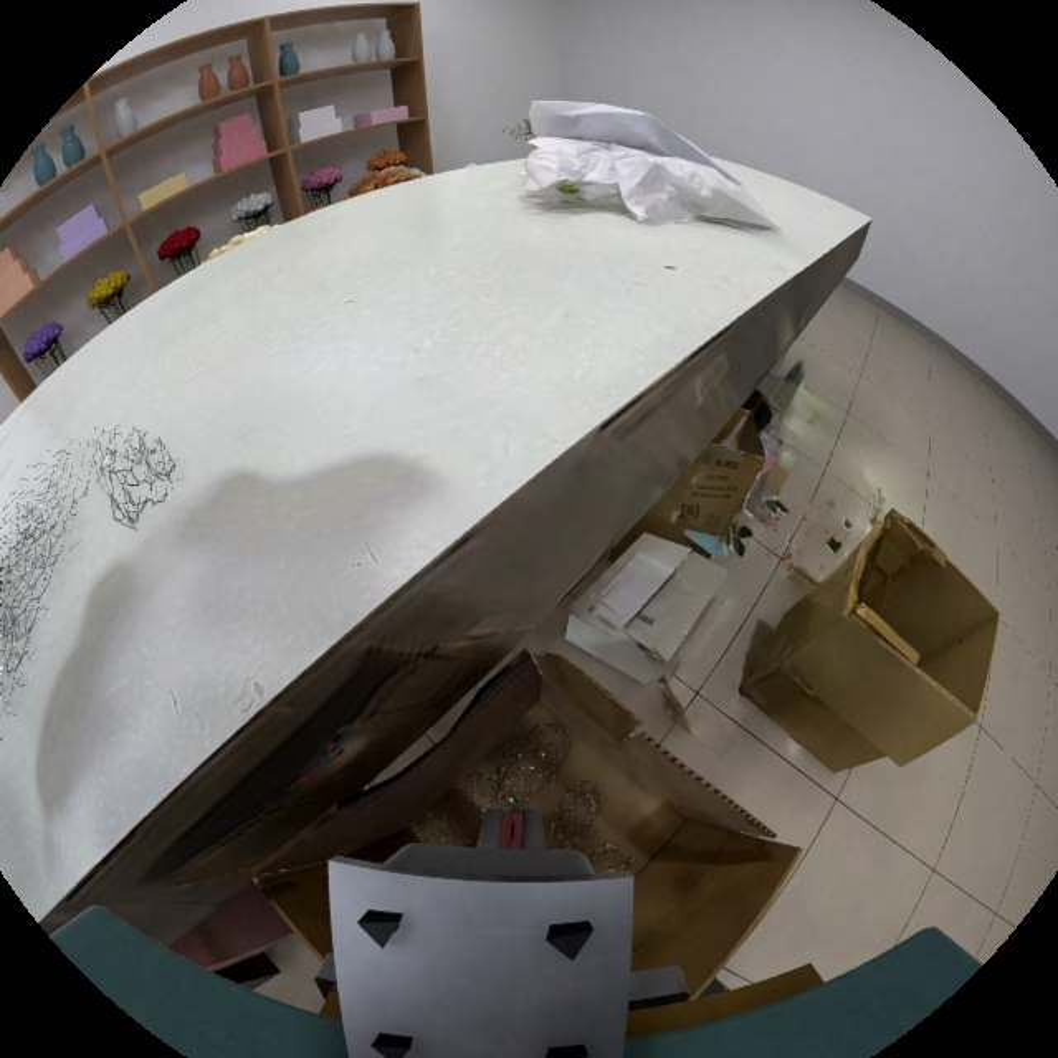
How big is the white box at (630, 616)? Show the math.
Physical span: about 31.8 cm
Opposite edges: (602, 659), (678, 544)
Span in the image = sqrt((678 - 602)^2 + (659 - 544)^2) = 138 px
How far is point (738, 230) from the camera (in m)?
0.44
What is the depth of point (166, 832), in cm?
10.7
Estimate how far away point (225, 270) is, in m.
0.41
